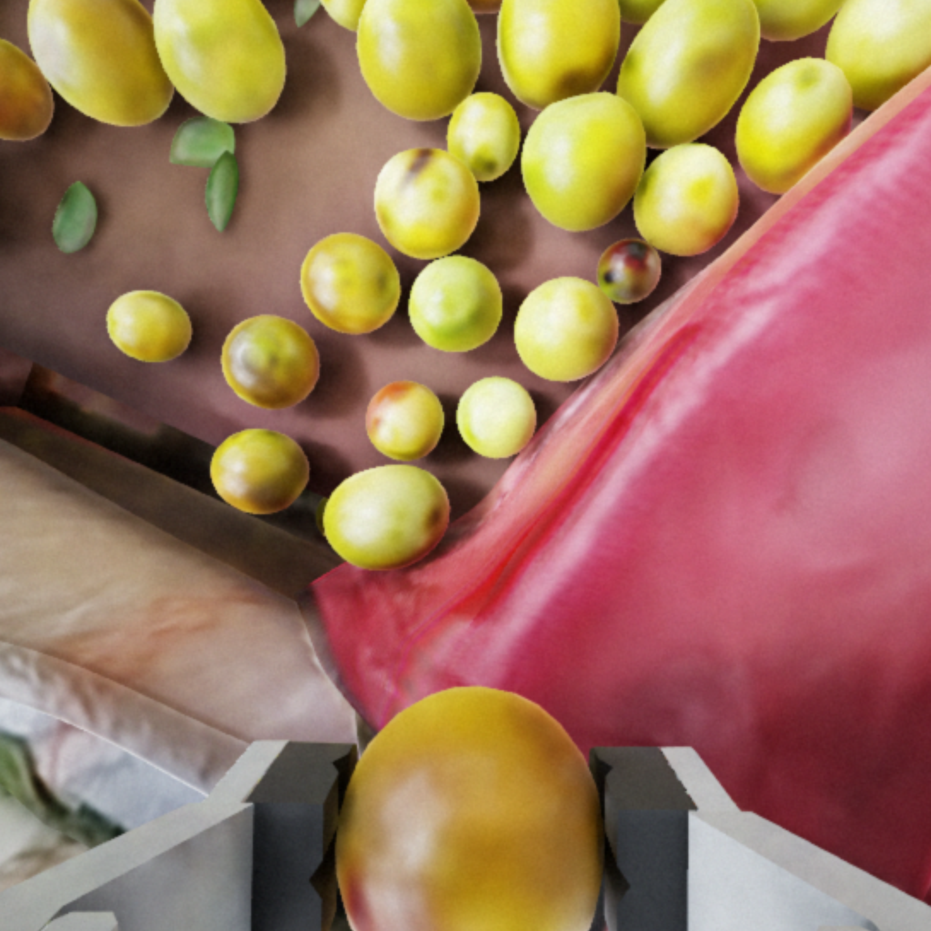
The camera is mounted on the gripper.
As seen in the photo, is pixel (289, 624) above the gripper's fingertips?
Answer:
Yes.
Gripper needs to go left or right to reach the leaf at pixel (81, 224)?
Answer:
Left.
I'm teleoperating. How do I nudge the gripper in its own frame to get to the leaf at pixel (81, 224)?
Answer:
Left 16.2 centimeters, up 14.7 centimeters, forward 12.9 centimeters.
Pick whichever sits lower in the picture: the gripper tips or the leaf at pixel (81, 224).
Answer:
The gripper tips.
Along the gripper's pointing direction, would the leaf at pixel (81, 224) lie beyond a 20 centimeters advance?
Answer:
No.
